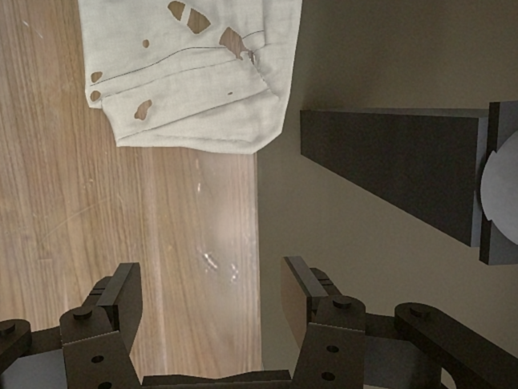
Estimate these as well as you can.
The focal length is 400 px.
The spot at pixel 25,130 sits 0.34 m from the gripper's fingertips.
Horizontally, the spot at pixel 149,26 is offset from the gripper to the left.
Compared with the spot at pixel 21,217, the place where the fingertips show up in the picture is lower.
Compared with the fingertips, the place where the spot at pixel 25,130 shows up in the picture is higher.
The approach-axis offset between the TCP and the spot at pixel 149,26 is 0.27 m.
